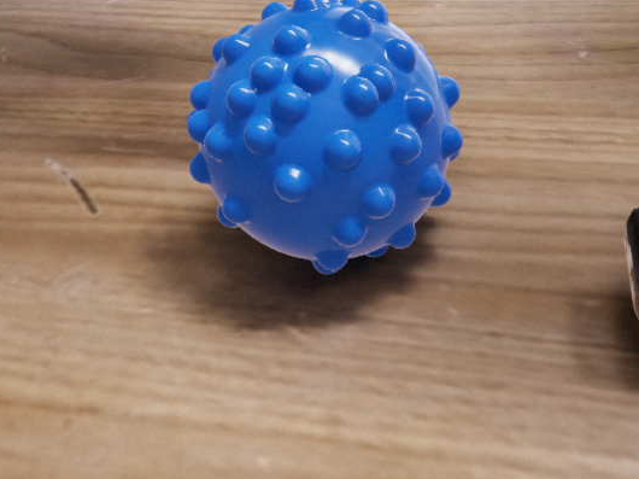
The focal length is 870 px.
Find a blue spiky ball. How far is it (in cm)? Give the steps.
Location: (315, 93)
Edge pixels: (227, 37), (415, 231)
Size in the image = sqrt((415 - 227)**2 + (231 - 37)**2) = 270 px
Physical size ~ 5.7 cm
Depth = focal length * physical size / size in the image = 870 * 5.7 / 270 = 18.4 cm
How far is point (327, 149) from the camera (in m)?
0.168
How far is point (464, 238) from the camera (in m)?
0.207
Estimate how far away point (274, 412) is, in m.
0.173
